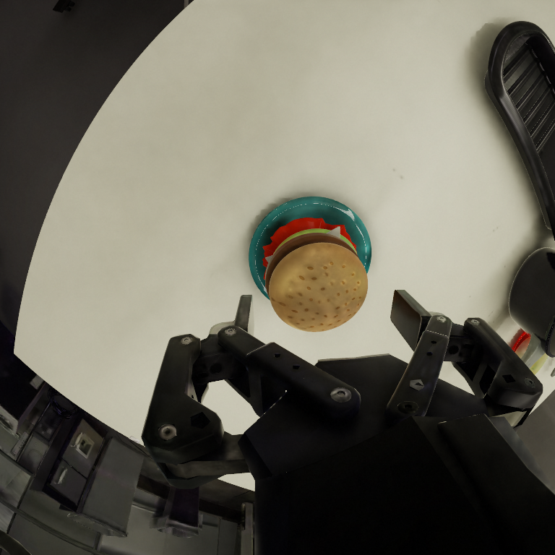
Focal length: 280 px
### Tell me how far it is between the round sesame bun near (298, 299) and the spot at pixel (150, 219).
(a) 2.6in
(b) 3.8in
(c) 5.5in
(d) 1.8in
c

### Work out how far the round sesame bun near (298, 299) is from the camera's viewpoint.
(a) 25.1in
(b) 6.4in
(c) 49.7in
(d) 12.7in
b

### Can you measure the spot at pixel (75, 280) to the spot at pixel (493, 323)?
(a) 19.1in
(b) 37.9in
a

### which one is more distant the spot at pixel (75, 280) or the spot at pixel (426, 132)
(a) the spot at pixel (426, 132)
(b) the spot at pixel (75, 280)
b

